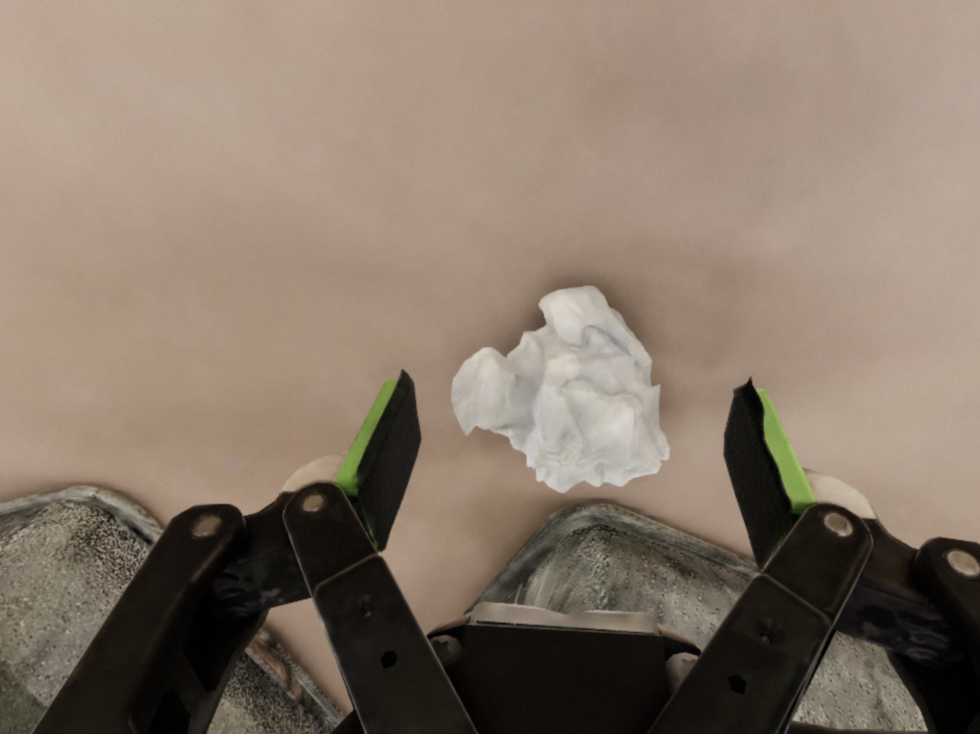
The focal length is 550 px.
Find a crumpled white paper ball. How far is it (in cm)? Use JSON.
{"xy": [595, 374], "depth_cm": 14.1}
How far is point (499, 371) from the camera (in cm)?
14.9
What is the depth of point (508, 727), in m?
0.076
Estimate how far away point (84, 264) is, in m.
0.179
